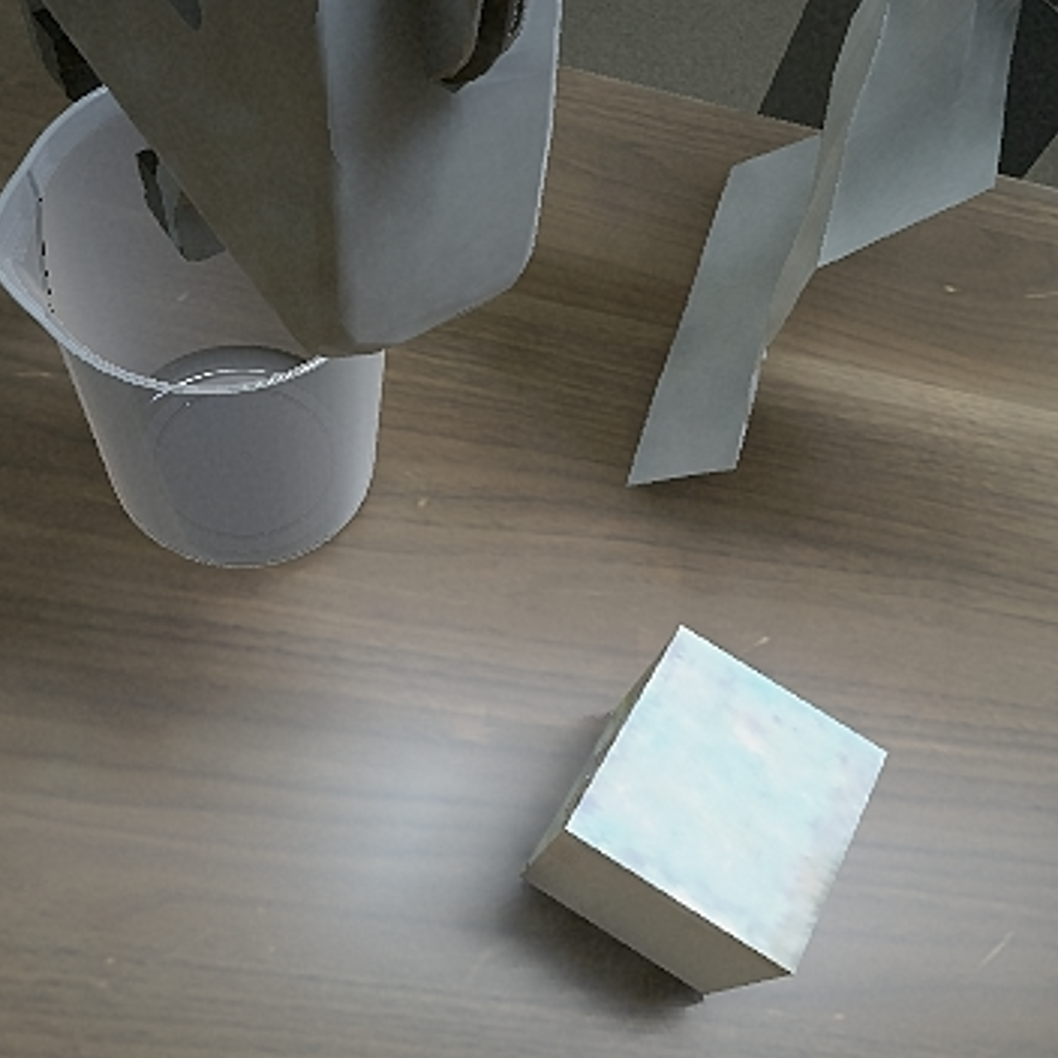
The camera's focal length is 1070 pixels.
Input: The white cube is how far from the camera? No need to be exact.
Output: About 21 cm from the camera.
Input: In this image, is the white cube narrower than 8 cm?
Output: yes
